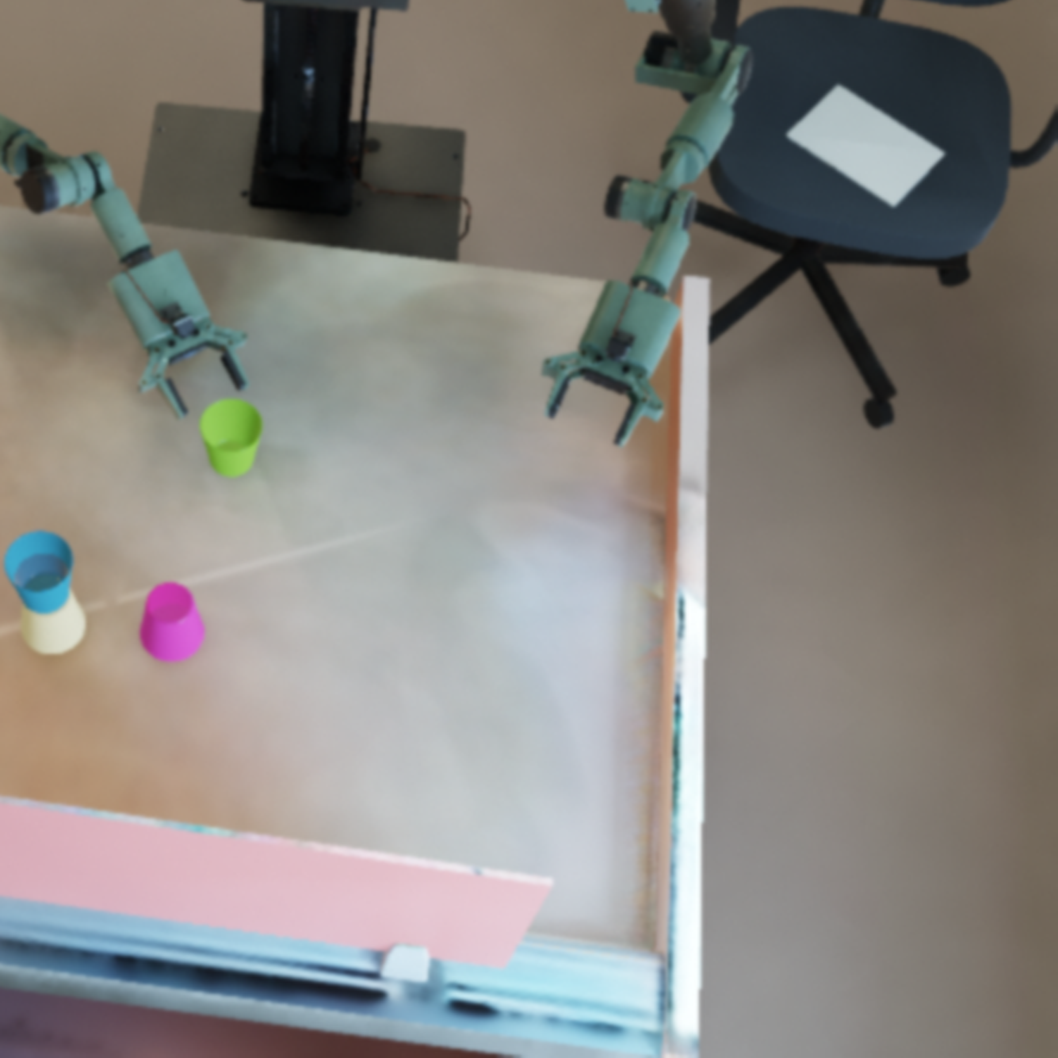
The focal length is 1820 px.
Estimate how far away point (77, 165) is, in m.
2.262
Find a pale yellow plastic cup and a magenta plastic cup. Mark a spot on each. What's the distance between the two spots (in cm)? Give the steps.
Pale yellow plastic cup: pixel (58, 635), depth ≈ 215.9 cm
Magenta plastic cup: pixel (165, 640), depth ≈ 215.0 cm
Gap across the image ≈ 12.8 cm
Depth gap = 215.9 − 215.0 = 0.9 cm
Total distance = √(gap across the image² + depth gap²) = √(12.8² + 0.9²) = 12.8 cm
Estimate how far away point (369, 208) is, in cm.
299.8
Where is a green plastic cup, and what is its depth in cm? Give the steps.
Location: (227, 448)
Edges: (230, 400), (230, 477)
Span in the image = 477 − 400 = 77 px
Real span ≈ 9.8 cm
Depth = focal length × real span ÷ span in the image = 1820 × 9.8 ÷ 77 = 231.6 cm
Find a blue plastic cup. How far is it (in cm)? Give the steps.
Location: (41, 562)
Edges: (39, 530), (39, 613)
Span in the image = 613 − 530 = 83 px
Real span ≈ 9.6 cm
Depth = focal length × real span ÷ span in the image = 1820 × 9.6 ÷ 83 = 210.5 cm
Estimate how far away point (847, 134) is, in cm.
296.2
